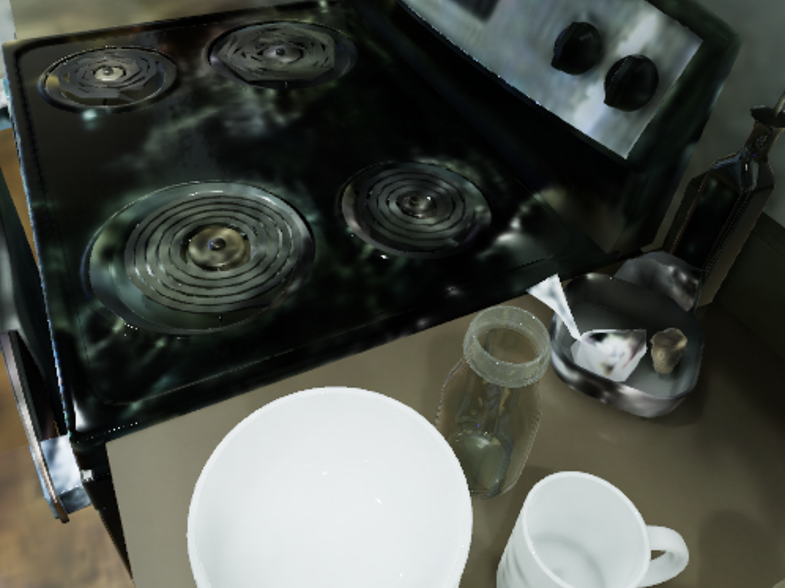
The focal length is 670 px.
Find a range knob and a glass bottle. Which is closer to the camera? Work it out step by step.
Range knob: pixel (579, 38), depth: about 69.0 cm
Glass bottle: pixel (472, 405), depth: about 47.1 cm
Compare the depths: 47.1 < 69.0
Closer to the camera: glass bottle
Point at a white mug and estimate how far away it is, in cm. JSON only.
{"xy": [579, 574], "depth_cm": 49.4}
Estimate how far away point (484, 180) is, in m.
0.86
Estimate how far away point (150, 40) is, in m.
1.08
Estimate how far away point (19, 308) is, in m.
0.76
